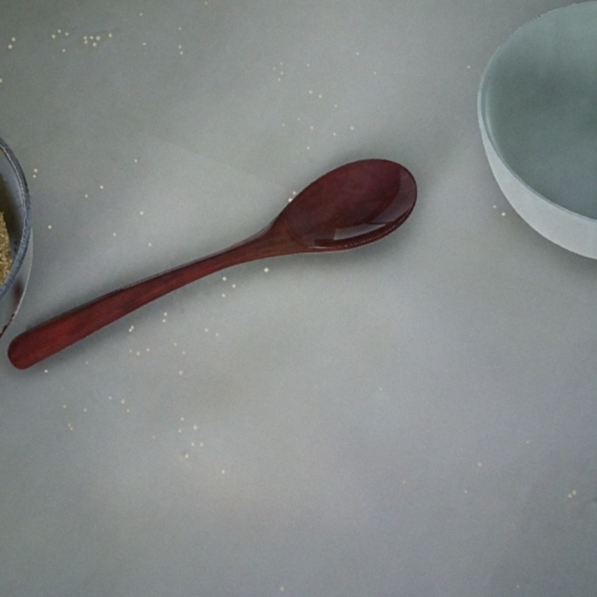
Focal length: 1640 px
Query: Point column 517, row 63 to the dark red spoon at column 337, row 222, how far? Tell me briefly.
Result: Approximately 0.100 m.
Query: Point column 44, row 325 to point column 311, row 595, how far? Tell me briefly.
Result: Approximately 0.155 m.
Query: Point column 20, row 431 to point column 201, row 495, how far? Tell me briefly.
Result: Approximately 0.076 m.
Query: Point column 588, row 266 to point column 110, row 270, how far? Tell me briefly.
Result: Approximately 0.197 m.
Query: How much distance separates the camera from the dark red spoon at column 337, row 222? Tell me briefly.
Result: About 0.685 m.
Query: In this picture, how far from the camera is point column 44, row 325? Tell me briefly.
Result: Looks like 0.654 m.
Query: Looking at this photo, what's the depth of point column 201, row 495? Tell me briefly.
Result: 0.618 m from the camera.
